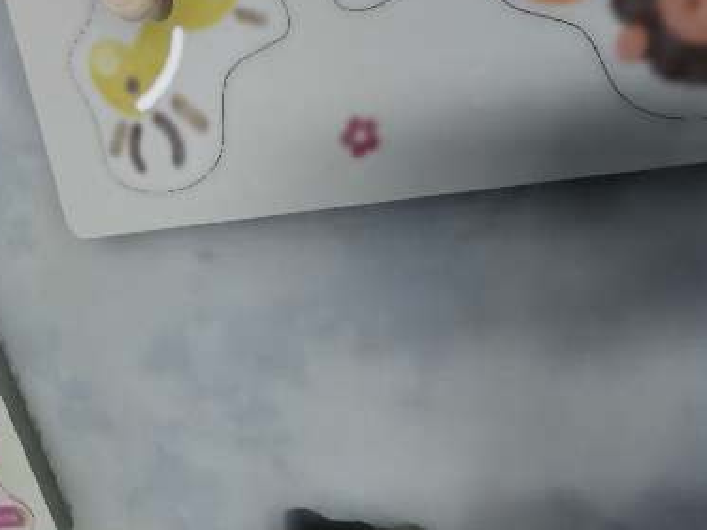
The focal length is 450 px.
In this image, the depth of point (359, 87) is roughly 9 centimeters.
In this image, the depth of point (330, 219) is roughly 11 centimeters.
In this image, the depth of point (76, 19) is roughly 10 centimeters.
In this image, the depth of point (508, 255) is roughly 10 centimeters.
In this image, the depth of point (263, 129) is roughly 10 centimeters.
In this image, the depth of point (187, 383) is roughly 12 centimeters.
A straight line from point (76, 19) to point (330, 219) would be 7 centimeters long.
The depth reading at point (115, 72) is 10 centimeters.
